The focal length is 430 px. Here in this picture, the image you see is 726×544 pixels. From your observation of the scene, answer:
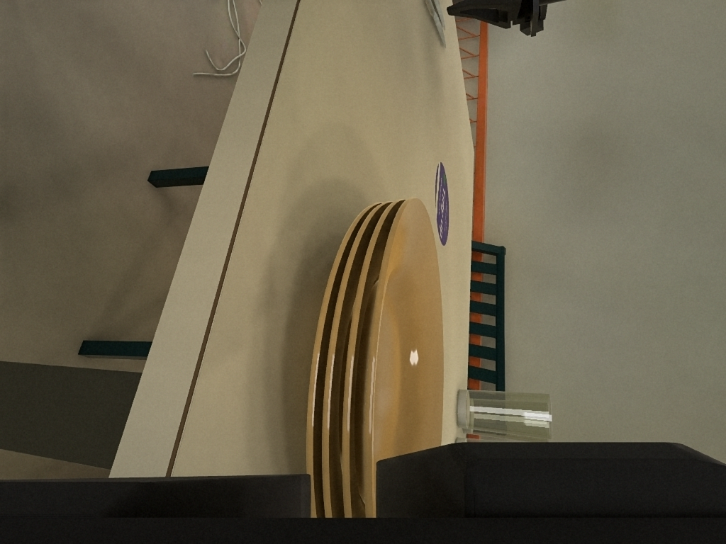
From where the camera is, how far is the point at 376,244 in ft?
0.620

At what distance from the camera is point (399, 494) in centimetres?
5.4

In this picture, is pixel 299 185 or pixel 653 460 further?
pixel 299 185

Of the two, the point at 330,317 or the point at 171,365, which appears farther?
the point at 330,317

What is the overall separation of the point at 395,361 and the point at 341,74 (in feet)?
0.619

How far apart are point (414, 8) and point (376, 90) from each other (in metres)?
0.205

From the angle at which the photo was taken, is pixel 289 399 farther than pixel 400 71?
No

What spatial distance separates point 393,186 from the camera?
37.8cm

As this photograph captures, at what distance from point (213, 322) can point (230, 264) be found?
2.3 centimetres

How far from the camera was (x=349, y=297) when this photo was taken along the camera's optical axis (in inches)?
7.38

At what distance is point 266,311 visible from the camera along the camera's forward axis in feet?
0.601

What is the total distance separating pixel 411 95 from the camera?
17.68 inches

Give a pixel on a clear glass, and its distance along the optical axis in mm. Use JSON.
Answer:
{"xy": [490, 405], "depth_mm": 696}

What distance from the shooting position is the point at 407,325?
1.039 feet

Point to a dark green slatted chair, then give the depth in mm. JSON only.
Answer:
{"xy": [500, 326], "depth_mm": 1136}

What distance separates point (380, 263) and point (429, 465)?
18.5 centimetres

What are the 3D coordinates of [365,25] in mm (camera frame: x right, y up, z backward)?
(2, 181, -313)

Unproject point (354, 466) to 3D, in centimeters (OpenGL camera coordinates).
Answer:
(-0.3, -7.6, -16.7)

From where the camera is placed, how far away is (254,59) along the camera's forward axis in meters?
0.210
